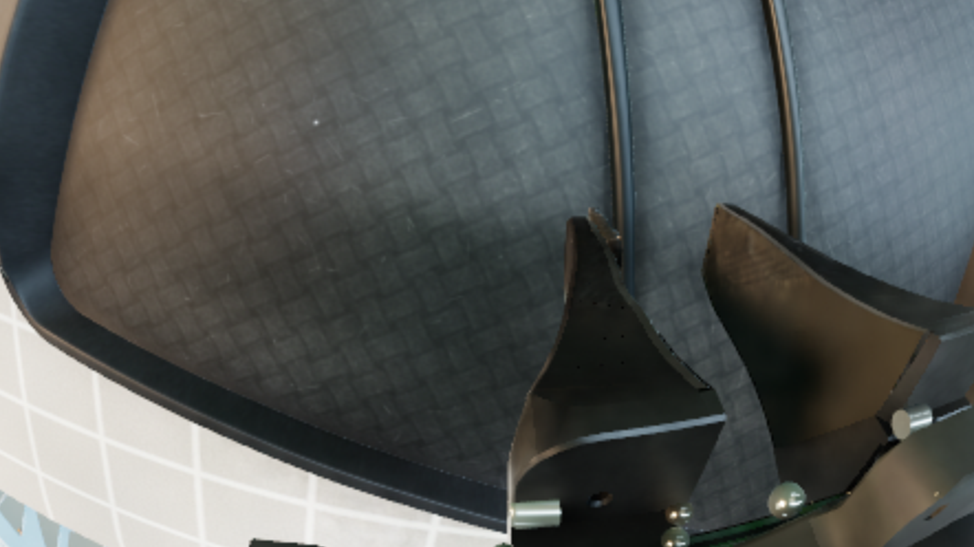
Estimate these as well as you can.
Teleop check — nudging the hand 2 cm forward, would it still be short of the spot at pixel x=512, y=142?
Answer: yes
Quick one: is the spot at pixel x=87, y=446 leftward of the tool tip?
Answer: yes
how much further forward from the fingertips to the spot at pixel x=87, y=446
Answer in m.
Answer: roughly 0.005 m
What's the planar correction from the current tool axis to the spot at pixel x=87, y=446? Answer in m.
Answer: left: 0.203 m / down: 0.119 m
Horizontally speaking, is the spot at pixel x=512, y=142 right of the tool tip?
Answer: no
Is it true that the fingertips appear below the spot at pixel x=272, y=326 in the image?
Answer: no
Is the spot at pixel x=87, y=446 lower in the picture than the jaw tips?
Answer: yes
